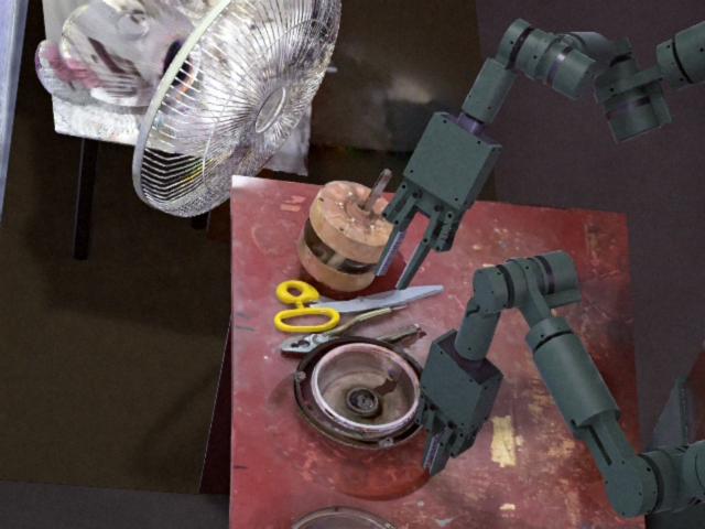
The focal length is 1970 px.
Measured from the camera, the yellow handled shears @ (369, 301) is 2.8 m away.
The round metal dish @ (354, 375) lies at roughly 2.7 m from the camera.
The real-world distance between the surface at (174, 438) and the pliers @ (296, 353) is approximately 0.9 m.
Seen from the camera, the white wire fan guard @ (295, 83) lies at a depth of 3.1 m.
